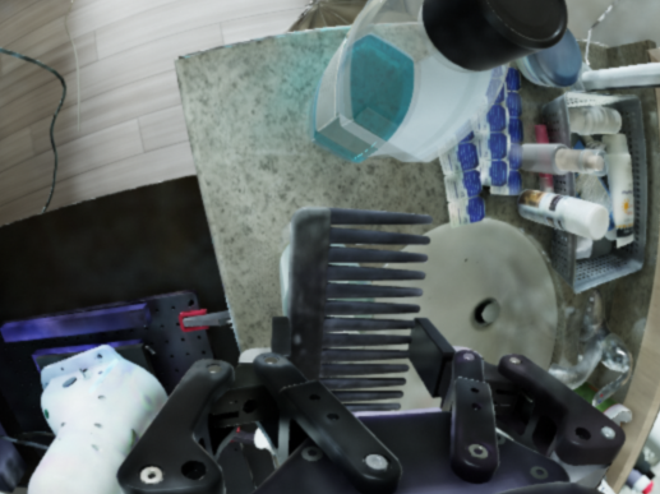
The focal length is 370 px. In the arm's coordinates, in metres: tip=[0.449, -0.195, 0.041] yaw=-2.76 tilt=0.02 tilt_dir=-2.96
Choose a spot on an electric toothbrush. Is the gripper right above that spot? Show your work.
Electric toothbrush: pixel (640, 79)
Going straight down, the gripper lands at: (327, 279)
Error right in the picture ≈ 0.327 m
Error up in the picture ≈ 0.218 m
Picture right, in the arm's axes = (cos(yaw), sin(yaw)) = (cos(-2.76), sin(-2.76)) = (-0.928, -0.372)
Picture up, in the arm's axes = (-sin(yaw), cos(yaw)) = (0.372, -0.928)
Move = error right · picture right + error up · picture up = 0.327 · (-0.928, -0.372) + 0.218 · (0.372, -0.928) = (-0.222, -0.324) m
New position = tip + move = (0.449, -0.195) + (-0.222, -0.324) = (0.227, -0.519) m
Distance to move = √((-0.222)² + (-0.324)²) = 0.393 m
Lined up (within 0.02 m)? 0.393 ≥ 0.02, so no
